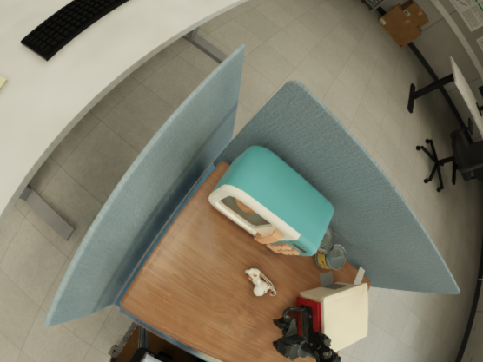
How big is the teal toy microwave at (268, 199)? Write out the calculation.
Actual size ≈ 21.7 cm
Endpoints: (228, 167), (321, 241)
Apparent size = √((321 - 228)² + (241 - 167)²) = 119 px
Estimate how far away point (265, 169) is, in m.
0.403
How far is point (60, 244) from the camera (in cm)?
85.9
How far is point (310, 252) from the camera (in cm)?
43.3
